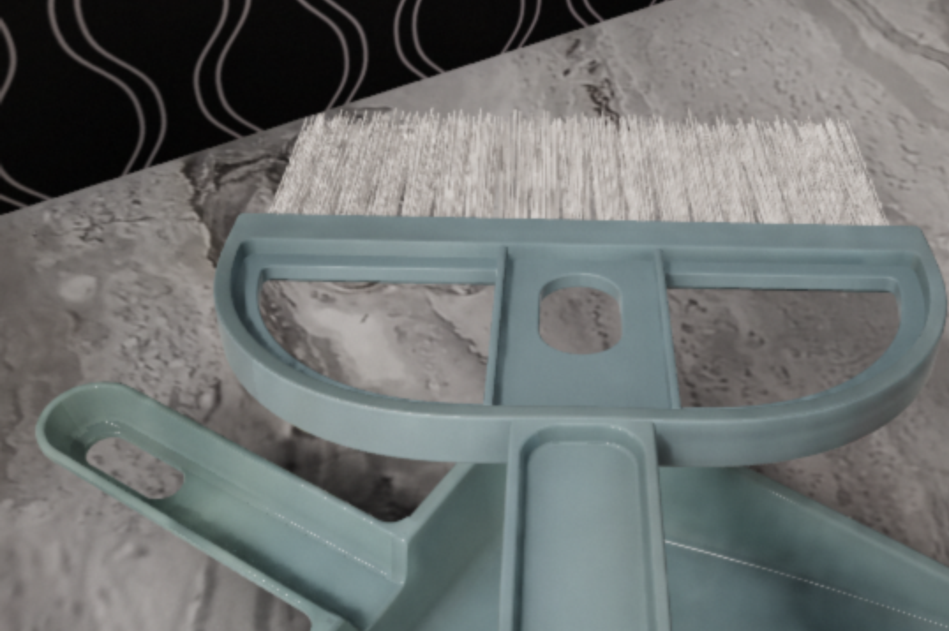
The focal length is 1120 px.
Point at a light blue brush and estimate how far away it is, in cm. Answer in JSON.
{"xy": [588, 466], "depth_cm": 13.3}
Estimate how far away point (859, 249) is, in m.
0.17
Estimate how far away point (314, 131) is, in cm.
20.1
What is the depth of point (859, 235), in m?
0.17
